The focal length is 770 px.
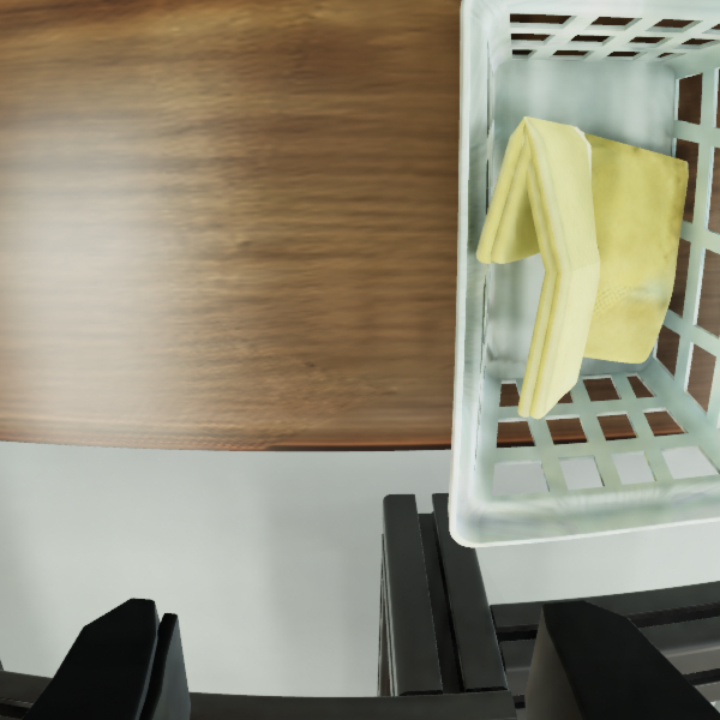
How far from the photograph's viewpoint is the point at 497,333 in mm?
251

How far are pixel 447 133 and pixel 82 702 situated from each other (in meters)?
0.190

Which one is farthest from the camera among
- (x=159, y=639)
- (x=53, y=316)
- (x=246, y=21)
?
(x=53, y=316)

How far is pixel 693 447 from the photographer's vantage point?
0.228 metres

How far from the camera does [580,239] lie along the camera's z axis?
6.98 inches

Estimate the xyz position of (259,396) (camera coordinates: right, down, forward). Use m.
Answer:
(-0.034, 0.013, 0.261)

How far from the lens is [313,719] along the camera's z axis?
24.7cm

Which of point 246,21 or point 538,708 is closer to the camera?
point 538,708

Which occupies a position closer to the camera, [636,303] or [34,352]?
[636,303]

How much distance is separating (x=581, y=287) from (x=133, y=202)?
0.139 metres

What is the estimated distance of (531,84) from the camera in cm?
21.8

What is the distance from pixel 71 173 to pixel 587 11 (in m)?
0.162

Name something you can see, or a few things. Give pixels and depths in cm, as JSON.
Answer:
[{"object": "white basket", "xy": [579, 94], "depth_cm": 22.0}, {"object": "yellow cloth", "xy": [613, 301], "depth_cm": 23.0}]

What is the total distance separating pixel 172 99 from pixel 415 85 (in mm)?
74

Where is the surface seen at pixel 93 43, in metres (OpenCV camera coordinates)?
(-0.082, -0.095, 0.212)

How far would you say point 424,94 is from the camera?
0.221m

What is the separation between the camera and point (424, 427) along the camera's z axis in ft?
0.875

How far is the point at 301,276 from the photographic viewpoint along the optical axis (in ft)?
0.800
